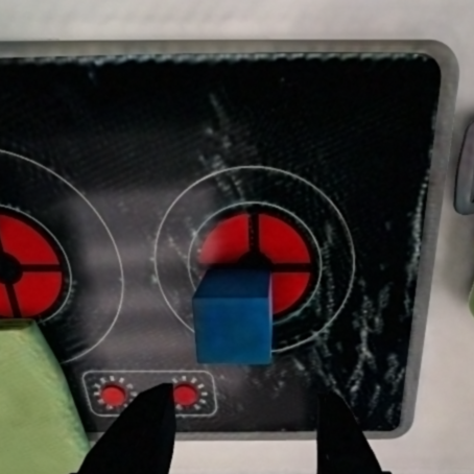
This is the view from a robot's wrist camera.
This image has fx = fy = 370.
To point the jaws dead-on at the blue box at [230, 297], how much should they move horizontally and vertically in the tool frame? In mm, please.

7 millimeters left / 34 millimeters up

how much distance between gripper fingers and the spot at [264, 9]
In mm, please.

147 millimeters

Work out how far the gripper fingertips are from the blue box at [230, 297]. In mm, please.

40 millimeters

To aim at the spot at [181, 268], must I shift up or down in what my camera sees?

Up

